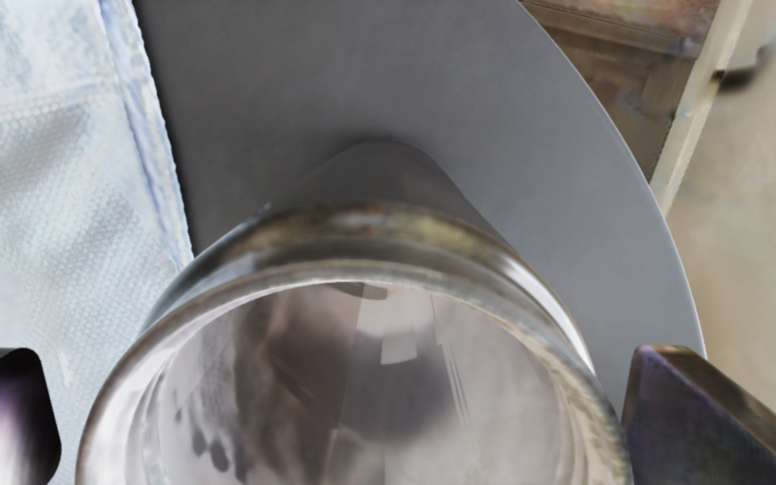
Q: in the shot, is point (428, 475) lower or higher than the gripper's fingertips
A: Lower
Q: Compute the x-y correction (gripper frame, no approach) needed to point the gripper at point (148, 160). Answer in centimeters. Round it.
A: Left: 13 cm; up: 2 cm
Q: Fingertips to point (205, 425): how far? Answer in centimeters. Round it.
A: About 4 cm
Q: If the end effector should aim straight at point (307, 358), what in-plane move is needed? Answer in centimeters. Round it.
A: Left: 2 cm; down: 4 cm
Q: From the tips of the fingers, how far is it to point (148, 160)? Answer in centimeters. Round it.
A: About 22 cm
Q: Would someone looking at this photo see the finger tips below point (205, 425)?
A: No
